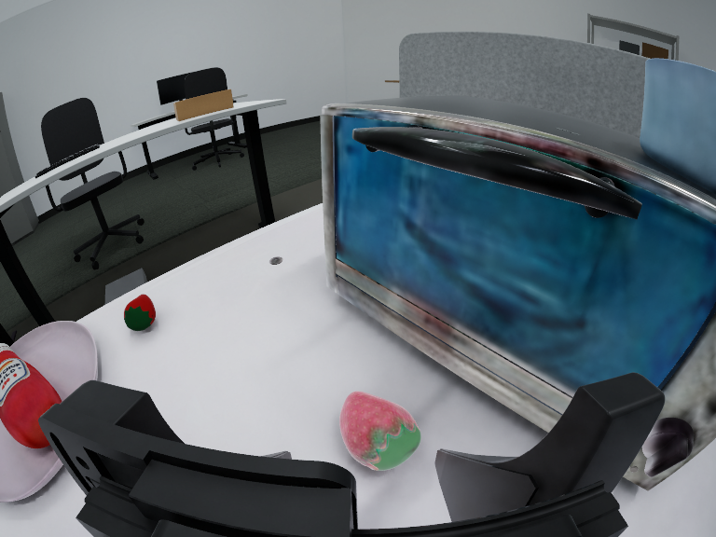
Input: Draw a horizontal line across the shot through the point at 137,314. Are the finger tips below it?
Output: Yes.
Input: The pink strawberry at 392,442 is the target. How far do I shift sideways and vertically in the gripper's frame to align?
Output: 1.8 centimetres to the right, 2.0 centimetres down.
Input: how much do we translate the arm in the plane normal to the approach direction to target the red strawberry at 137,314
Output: 25.6 centimetres to the left, 0.1 centimetres up.
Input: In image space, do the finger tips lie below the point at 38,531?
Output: No.
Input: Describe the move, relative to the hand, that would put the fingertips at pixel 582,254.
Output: 11.5 centimetres to the right, 10.0 centimetres up, 2.6 centimetres forward.
